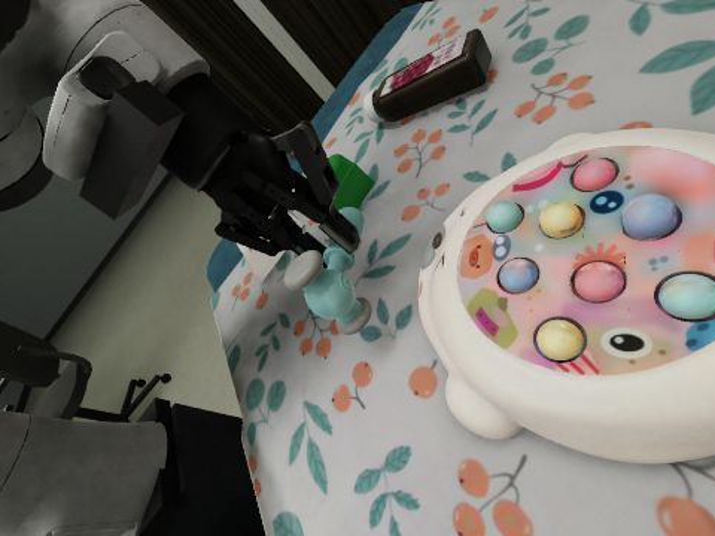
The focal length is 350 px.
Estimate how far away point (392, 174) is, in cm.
43.7
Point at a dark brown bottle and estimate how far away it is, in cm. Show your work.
Position in the image: (419, 90)
Opposite edges: (375, 108), (489, 51)
Size in the image = sqrt((489 - 375)**2 + (108 - 51)**2) = 127 px
True size ~ 14.7 cm
Distance from the camera = focal length * true size / size in the image = 350 * 14.7 / 127 = 40.5 cm
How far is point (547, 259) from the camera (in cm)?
21.2
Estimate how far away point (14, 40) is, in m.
0.191
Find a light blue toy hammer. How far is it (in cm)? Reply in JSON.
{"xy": [304, 271], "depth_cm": 25.3}
